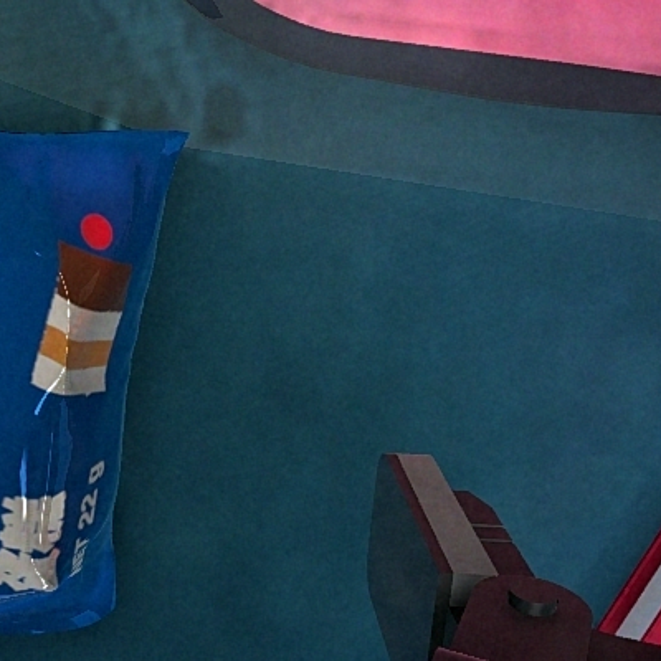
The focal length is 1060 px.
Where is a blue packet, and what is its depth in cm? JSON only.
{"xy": [68, 337], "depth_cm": 19.0}
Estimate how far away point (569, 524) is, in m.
0.253
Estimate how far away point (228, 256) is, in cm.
23.6
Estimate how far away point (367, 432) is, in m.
0.247
